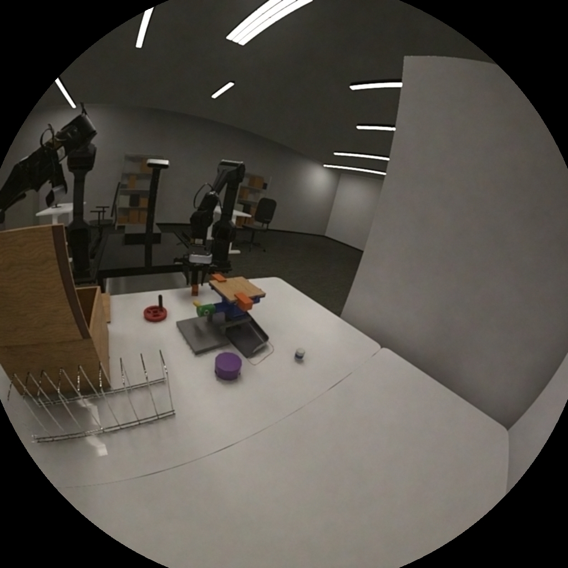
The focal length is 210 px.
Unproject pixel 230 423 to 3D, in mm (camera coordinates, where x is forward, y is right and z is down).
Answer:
(313, -96, 250)

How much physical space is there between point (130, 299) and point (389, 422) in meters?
0.801

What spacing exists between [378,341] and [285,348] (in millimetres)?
357

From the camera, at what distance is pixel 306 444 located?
0.303m

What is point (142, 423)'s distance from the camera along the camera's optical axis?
0.809 ft

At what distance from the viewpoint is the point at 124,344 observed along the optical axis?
1.286 ft

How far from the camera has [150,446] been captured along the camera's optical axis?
21.7 centimetres

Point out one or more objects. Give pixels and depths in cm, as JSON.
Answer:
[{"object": "blue mechanical apparatus", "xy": [234, 312], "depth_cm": 52.8}, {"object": "wooden board", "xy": [228, 289], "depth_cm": 51.5}, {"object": "grey stand", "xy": [212, 338], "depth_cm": 50.0}, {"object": "cap", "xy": [230, 371], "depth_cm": 39.6}, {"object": "handwheel", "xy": [151, 309], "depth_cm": 54.0}]

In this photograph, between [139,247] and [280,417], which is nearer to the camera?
[280,417]

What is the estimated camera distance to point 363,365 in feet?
1.798

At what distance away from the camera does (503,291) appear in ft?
1.173

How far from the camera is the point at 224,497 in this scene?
0.183 metres

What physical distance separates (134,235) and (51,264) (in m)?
1.044

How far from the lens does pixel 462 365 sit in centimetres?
45.3

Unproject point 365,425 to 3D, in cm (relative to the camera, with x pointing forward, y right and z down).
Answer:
(35.6, 17.4, 30.0)

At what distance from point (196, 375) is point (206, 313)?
0.155m

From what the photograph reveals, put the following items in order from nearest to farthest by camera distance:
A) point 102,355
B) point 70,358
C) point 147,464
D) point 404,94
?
point 147,464, point 70,358, point 102,355, point 404,94

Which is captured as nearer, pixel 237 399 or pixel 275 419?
pixel 275 419
